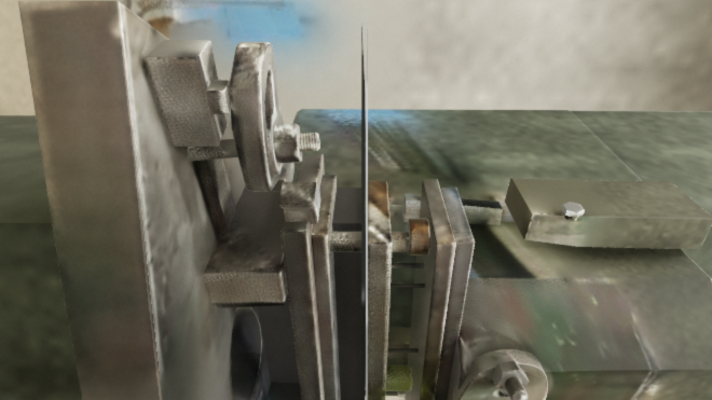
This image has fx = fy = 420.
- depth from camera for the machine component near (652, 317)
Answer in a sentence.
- The depth is 52.8 centimeters.
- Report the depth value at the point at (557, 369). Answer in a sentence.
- It's about 50.6 centimeters away.
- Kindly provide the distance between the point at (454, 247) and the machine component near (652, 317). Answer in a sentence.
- They're about 30.2 centimeters apart.
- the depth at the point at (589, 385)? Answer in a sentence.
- I'd say 52.0 centimeters.
